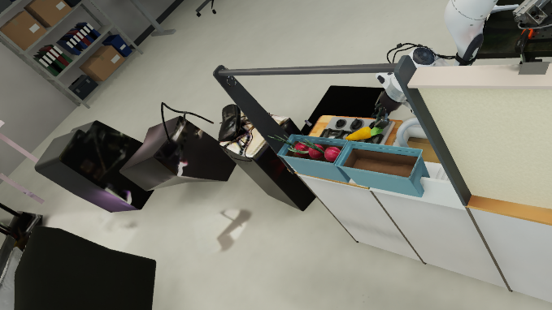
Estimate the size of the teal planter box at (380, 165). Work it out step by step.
True span ≈ 27.5 cm
Edges: (339, 157), (429, 175)
Span in the image = √((429 - 339)² + (175 - 157)²) = 92 px
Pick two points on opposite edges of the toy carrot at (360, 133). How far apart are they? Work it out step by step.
True span ≈ 13.6 cm
Edges: (345, 137), (381, 129)
Span in the image = √((381 - 345)² + (137 - 129)²) = 37 px
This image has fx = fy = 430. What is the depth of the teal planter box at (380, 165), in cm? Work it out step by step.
Distance = focal length × true span / span in the image = 430 × 27.5 / 92 = 128.5 cm
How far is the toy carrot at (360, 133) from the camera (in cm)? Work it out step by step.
Distance = focal length × true span / span in the image = 430 × 13.6 / 37 = 158.1 cm
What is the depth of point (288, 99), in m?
3.13
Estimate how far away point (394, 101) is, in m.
1.40
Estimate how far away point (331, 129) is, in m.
1.66
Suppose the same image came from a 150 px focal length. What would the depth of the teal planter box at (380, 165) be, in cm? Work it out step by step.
Distance = focal length × true span / span in the image = 150 × 27.5 / 92 = 44.8 cm
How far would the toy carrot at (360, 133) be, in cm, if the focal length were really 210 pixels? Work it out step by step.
Distance = focal length × true span / span in the image = 210 × 13.6 / 37 = 77.2 cm
